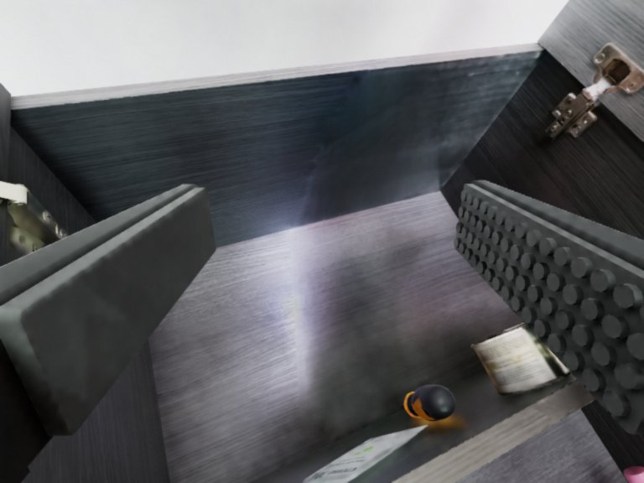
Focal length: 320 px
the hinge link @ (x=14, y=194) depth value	20.2 cm
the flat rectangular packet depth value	24.9 cm
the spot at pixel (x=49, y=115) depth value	25.4 cm
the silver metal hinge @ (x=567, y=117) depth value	39.1 cm
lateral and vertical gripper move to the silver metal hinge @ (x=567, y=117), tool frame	29.2 cm to the right and 2.1 cm up
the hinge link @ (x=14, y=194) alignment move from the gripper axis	19.7 cm to the left and 1.9 cm down
